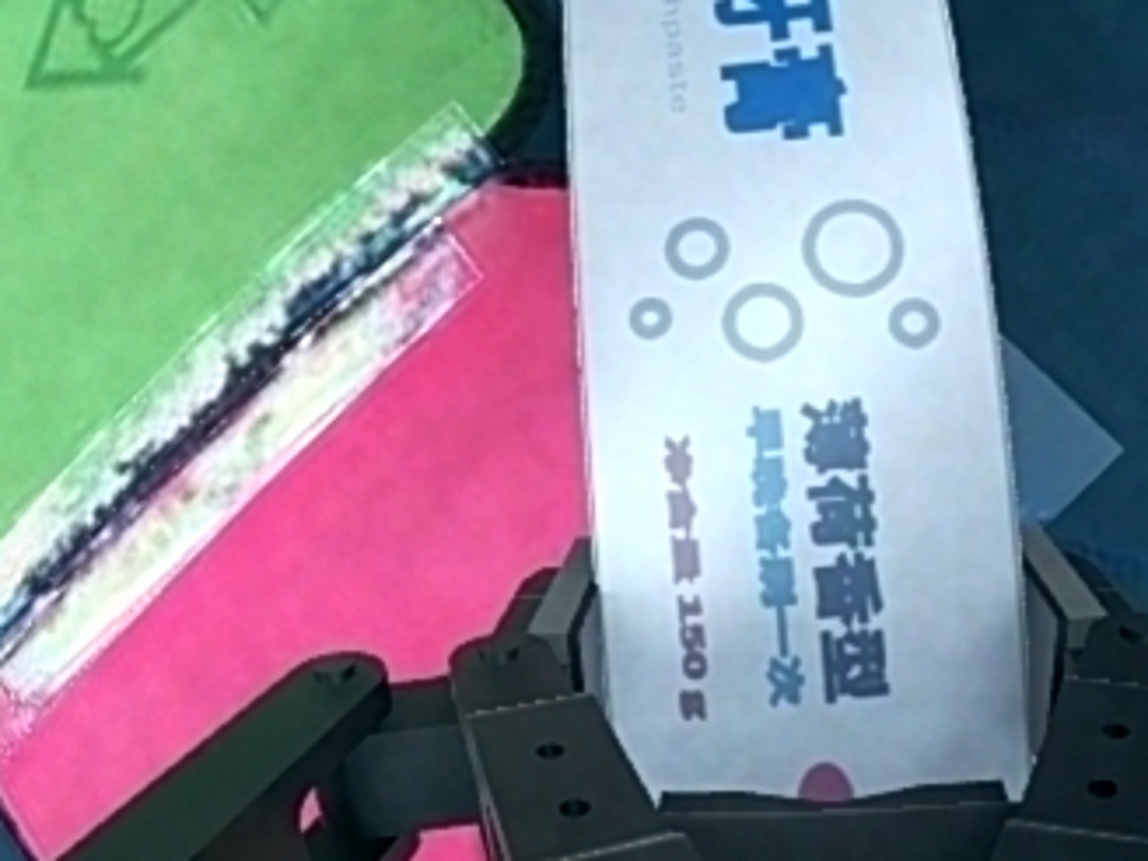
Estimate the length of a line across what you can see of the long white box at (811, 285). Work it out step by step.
True size: about 5.6 cm
Edges: (577, 304), (989, 272)
Size in pixels = sqrt((989 - 577)^2 + (304 - 272)^2) = 413 px
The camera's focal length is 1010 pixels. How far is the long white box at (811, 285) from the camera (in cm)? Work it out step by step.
Depth = focal length * true size / size in pixels = 1010 * 5.6 / 413 = 13.7 cm
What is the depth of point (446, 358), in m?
0.271
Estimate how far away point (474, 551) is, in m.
0.264
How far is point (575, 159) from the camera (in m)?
0.140
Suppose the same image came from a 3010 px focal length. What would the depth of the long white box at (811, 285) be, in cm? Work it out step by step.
Depth = focal length * true size / size in pixels = 3010 * 5.6 / 413 = 40.8 cm
